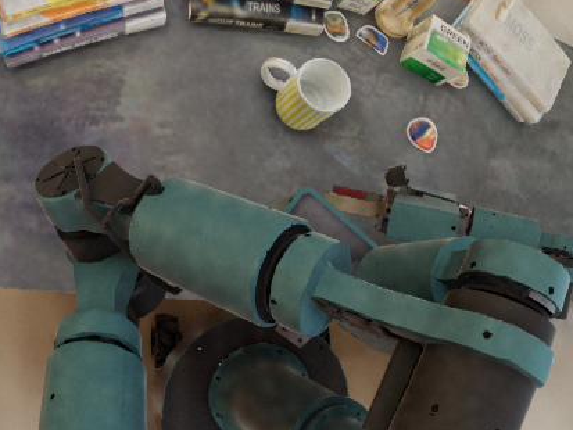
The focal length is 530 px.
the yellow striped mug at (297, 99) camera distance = 69.7 cm
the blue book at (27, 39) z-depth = 61.5 cm
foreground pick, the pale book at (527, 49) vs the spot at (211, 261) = The spot at (211, 261)
